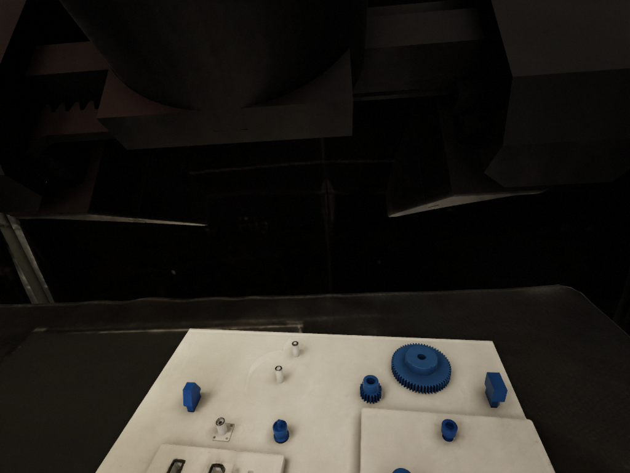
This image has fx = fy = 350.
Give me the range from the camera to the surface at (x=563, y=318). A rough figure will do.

45 cm

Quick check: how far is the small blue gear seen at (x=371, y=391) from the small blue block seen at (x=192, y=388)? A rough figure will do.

18 cm

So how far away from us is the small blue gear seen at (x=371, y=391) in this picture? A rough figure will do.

35 cm

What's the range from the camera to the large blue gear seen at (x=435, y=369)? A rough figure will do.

37 cm

